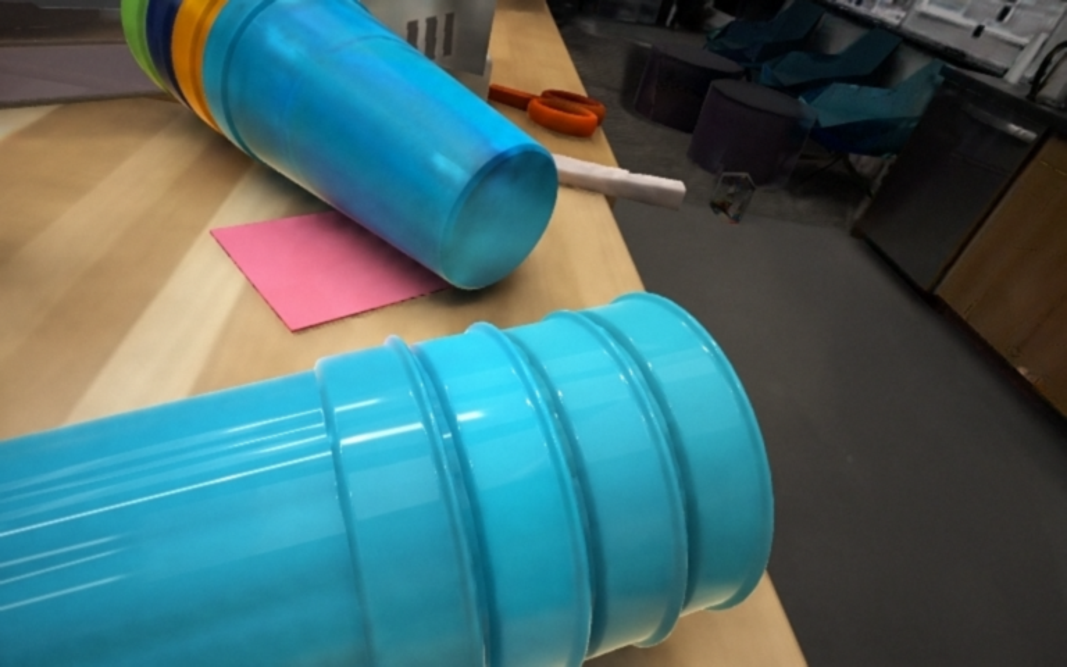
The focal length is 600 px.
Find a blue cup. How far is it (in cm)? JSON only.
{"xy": [461, 177], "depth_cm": 20.8}
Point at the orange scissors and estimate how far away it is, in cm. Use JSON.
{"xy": [589, 111], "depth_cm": 46.5}
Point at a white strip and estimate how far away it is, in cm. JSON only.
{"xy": [592, 182], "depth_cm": 37.5}
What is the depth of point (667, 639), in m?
0.154
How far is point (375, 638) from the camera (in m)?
0.086
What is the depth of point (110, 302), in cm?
20.9
